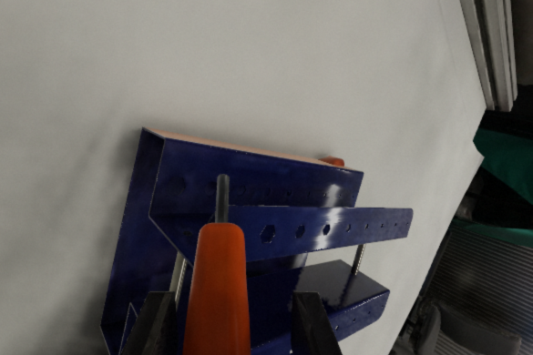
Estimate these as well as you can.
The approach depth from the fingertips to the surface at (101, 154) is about 7.0 centimetres.
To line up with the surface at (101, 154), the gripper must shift left.
